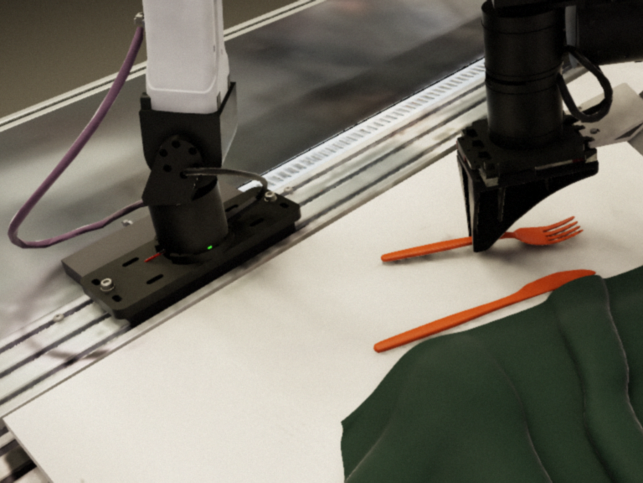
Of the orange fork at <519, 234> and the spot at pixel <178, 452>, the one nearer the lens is the spot at pixel <178, 452>.
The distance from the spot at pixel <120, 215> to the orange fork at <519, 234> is 37.9 centimeters.
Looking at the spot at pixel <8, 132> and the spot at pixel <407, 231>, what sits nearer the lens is the spot at pixel <407, 231>.
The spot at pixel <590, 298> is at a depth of 58.7 centimeters.
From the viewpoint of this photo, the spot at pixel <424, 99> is 95.1 centimeters away.
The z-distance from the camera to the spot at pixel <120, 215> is 76.7 centimeters.
